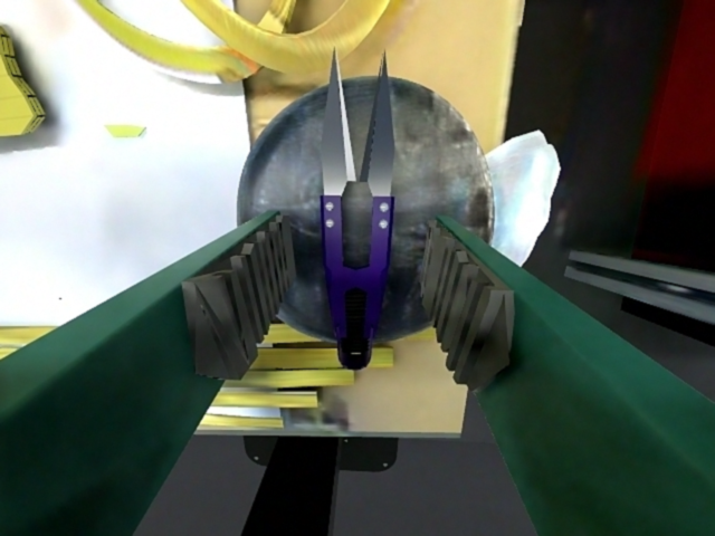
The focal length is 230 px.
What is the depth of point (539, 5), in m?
0.699
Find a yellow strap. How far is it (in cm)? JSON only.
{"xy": [253, 400], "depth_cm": 17.7}
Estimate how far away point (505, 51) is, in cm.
12.4
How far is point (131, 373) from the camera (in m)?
0.027
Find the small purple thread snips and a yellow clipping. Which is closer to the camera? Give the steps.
Small purple thread snips: at (348, 296), depth ≈ 8.7 cm
Yellow clipping: at (132, 128), depth ≈ 13.4 cm
Compare the depths: 8.7 < 13.4
Answer: small purple thread snips
